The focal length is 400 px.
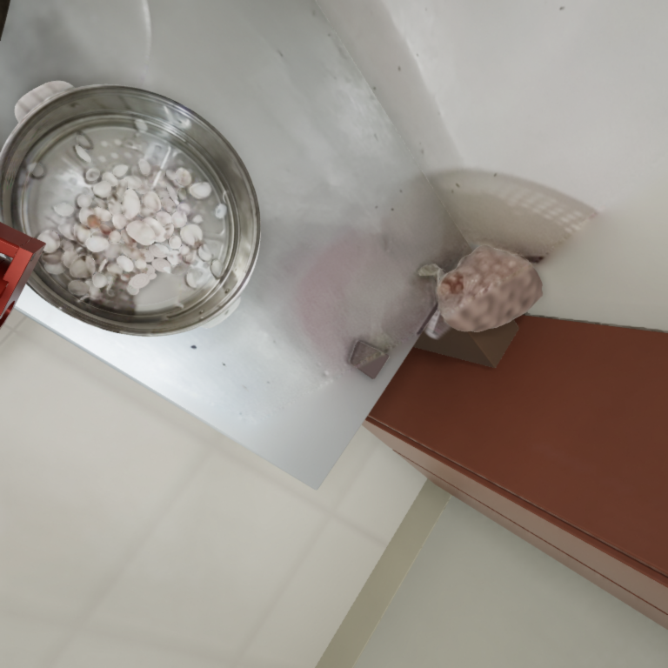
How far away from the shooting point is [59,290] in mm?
474

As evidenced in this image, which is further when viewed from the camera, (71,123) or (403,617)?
(403,617)

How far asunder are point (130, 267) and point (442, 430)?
31.76 inches

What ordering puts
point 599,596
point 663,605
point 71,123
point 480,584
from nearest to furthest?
point 71,123 < point 663,605 < point 599,596 < point 480,584

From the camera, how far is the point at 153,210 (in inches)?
20.47

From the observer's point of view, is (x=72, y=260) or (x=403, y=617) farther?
(x=403, y=617)

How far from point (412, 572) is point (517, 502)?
1.034 meters

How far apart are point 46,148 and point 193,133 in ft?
0.538

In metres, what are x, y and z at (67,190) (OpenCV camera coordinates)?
(-0.318, -0.171, 0.475)

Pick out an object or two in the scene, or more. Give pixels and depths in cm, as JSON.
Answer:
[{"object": "steel pot", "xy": [24, 197], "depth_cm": 45.3}, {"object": "pinkish-beige sack", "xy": [470, 303], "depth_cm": 81.9}, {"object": "shallot", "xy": [141, 232], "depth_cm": 51.0}]

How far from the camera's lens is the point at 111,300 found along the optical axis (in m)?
0.518

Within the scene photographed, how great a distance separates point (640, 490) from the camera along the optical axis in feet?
2.248

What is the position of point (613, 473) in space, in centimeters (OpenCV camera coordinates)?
(50.9, 25.4, 72.5)

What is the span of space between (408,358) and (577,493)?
60.1cm

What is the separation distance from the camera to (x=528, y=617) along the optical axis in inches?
51.48

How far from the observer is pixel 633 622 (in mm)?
1149

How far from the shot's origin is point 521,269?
0.867 m

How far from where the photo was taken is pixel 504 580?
141.4 cm
